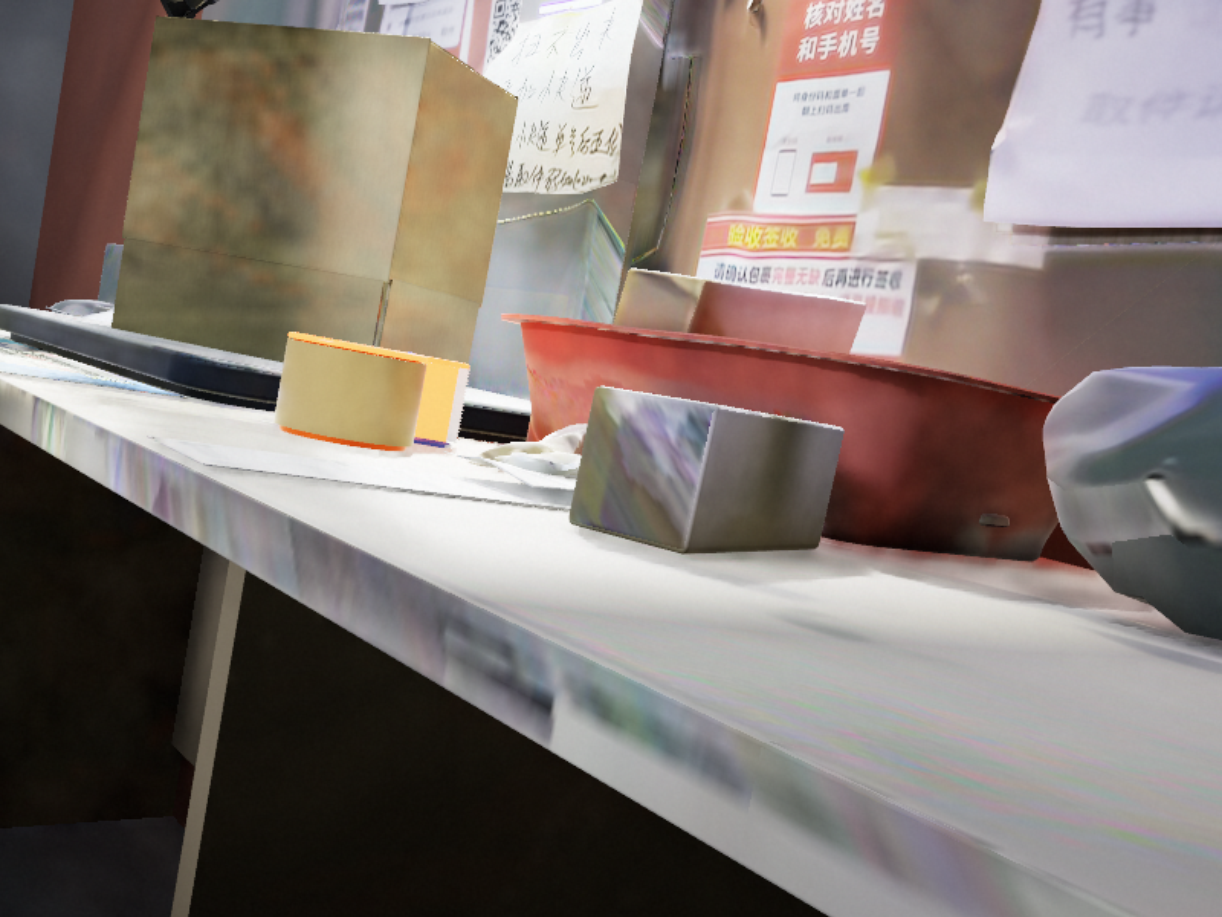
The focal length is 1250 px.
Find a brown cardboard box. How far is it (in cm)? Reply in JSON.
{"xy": [260, 164], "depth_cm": 97.2}
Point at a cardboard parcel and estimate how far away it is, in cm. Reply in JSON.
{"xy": [700, 477], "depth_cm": 49.2}
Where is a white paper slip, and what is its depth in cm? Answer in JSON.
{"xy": [368, 473], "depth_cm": 56.4}
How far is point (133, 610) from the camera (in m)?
1.895
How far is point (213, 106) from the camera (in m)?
0.989
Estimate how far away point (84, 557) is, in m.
1.837
